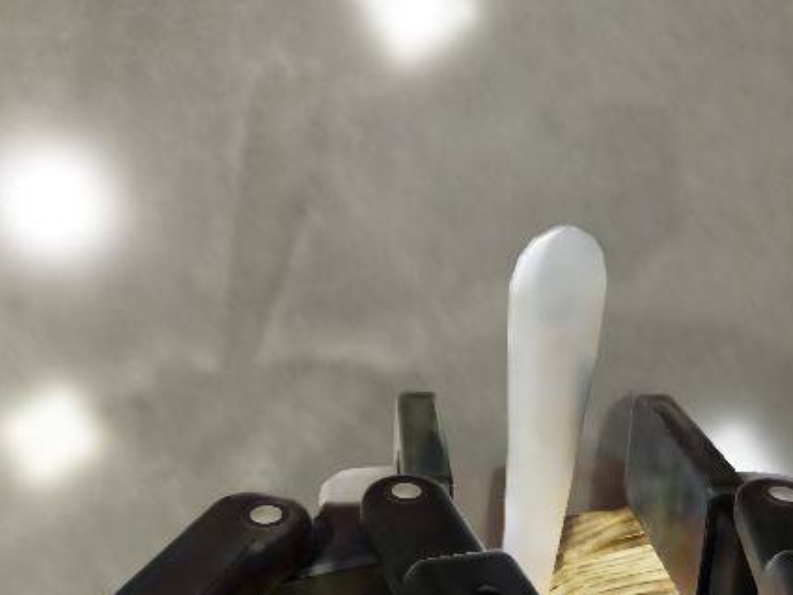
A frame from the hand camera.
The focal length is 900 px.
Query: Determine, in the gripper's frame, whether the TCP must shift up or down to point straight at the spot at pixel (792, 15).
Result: up
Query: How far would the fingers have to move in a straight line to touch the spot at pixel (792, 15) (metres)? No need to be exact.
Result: roughly 0.16 m
